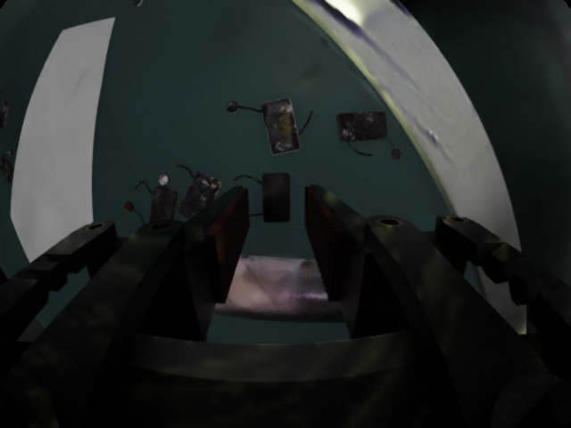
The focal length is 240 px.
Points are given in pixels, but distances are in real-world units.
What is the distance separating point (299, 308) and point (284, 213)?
0.056m

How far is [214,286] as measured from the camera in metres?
0.062

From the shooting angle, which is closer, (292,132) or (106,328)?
(106,328)

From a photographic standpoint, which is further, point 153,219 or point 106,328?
point 153,219

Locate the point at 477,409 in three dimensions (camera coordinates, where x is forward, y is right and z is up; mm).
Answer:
(9, 13, -13)

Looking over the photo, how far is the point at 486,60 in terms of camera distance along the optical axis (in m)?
0.119

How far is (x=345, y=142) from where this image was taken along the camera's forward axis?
0.136 m

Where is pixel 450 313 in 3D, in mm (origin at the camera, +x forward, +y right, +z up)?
(19, 17, -10)

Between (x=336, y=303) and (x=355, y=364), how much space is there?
10.9 cm

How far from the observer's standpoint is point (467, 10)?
0.107m

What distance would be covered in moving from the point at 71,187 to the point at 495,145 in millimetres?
340

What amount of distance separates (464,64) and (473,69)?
10mm

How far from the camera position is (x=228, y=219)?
0.246ft

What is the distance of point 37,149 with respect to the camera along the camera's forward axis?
0.413 feet

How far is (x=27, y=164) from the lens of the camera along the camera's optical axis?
0.421 ft

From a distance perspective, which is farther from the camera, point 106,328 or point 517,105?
point 517,105

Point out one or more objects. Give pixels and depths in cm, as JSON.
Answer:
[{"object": "white paper sheet", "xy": [37, 208], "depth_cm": 14.0}]

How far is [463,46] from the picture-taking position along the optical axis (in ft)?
0.386
